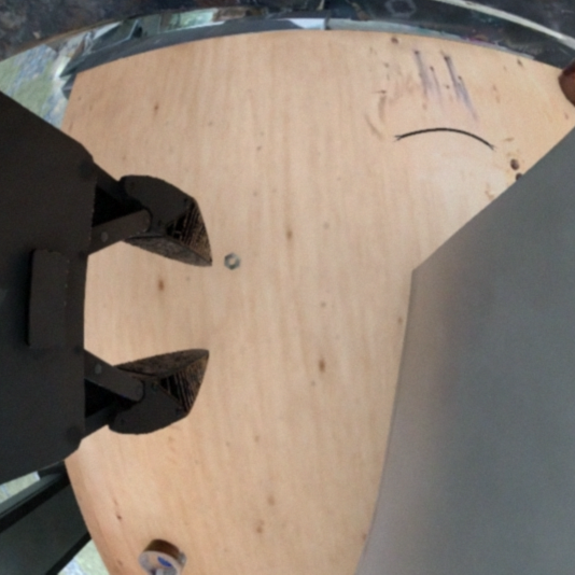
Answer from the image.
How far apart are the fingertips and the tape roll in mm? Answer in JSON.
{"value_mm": 242}
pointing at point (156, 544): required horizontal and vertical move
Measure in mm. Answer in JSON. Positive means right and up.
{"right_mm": -81, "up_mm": -226}
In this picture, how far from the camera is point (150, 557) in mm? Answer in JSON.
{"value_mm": 189}
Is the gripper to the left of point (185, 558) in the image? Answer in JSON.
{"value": false}
